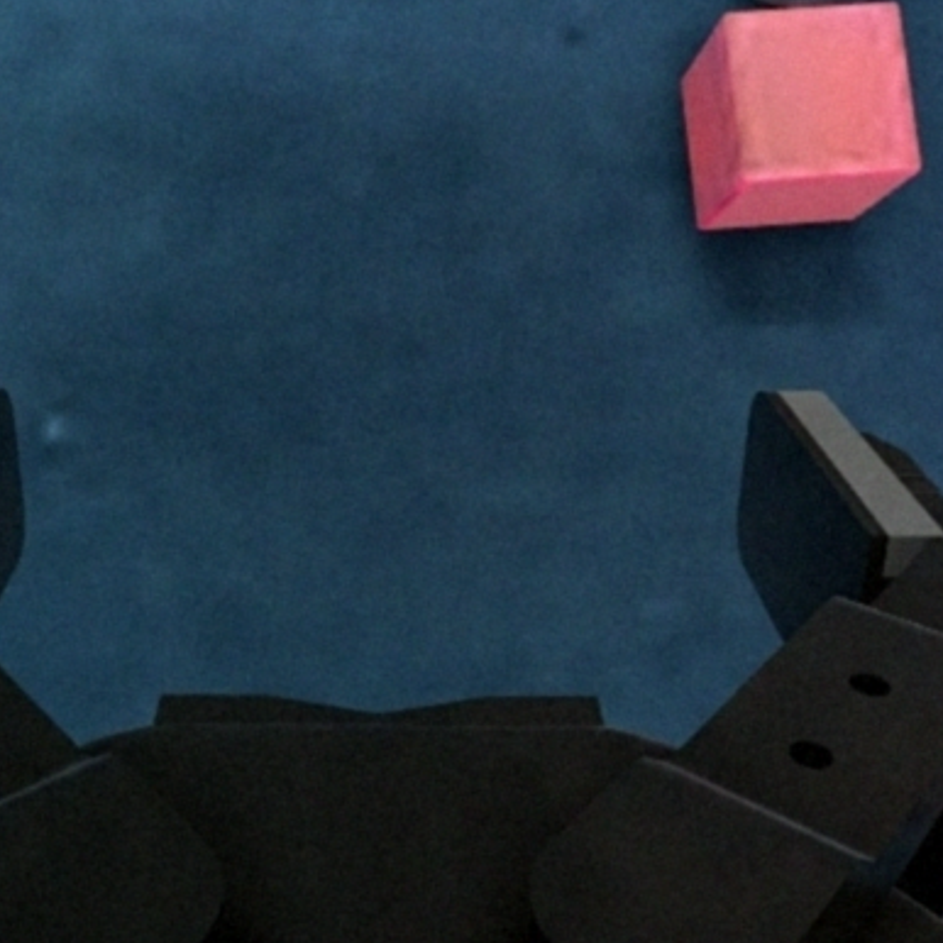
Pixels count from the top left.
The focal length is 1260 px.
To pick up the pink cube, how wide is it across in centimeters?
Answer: 4.8
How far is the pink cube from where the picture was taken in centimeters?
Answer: 24.9
